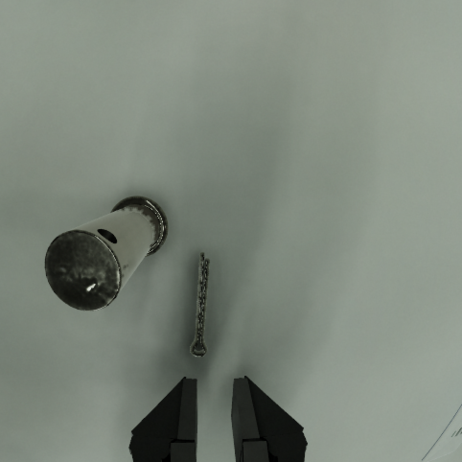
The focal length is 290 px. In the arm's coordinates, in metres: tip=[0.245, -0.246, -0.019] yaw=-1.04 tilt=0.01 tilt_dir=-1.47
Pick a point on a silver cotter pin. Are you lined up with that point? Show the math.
Silver cotter pin: at (202, 352)
Where the gripper would land: (213, 376)
Gap right in the picture ≈ -0.005 m
Gap up in the picture ≈ 0.018 m
Picture right, in the arm's axes = (cos(yaw), sin(yaw)) = (cos(-1.04), sin(-1.04)) = (0.506, -0.862)
Picture up, in the arm's axes = (-sin(yaw), cos(yaw)) = (0.862, 0.506)
Move = gap right · picture right + gap up · picture up = -0.005 · (0.506, -0.862) + 0.018 · (0.862, 0.506) = (0.013, 0.013) m
Goal = tip + move = (0.245, -0.246) + (0.013, 0.013) = (0.258, -0.233) m
Distance to move = √(0.013² + 0.013²) = 0.018 m
Lined up (within 0.02 m)? 0.018 < 0.02, so yes
